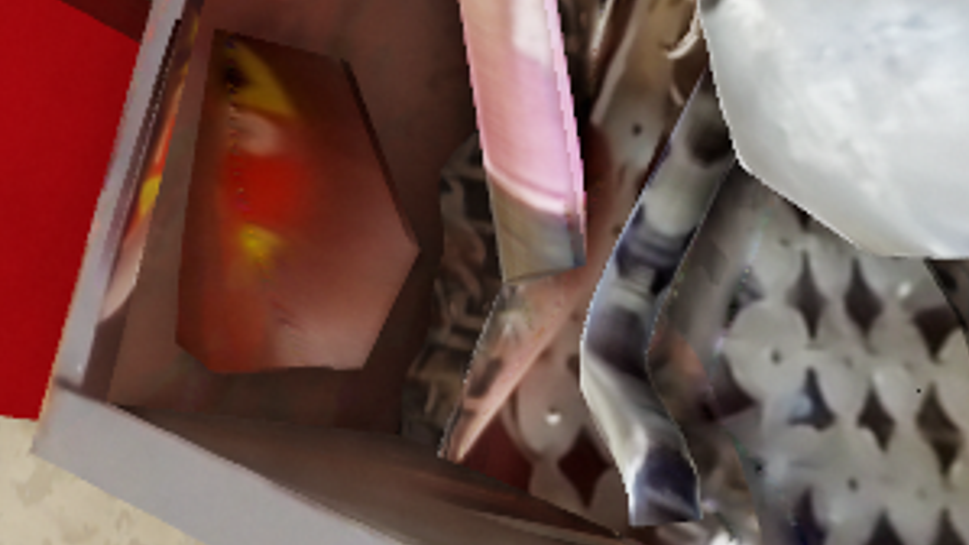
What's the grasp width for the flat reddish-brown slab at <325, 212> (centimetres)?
5.4
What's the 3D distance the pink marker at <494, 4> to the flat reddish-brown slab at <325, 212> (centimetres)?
6.4
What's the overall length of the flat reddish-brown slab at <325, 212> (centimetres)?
7.7
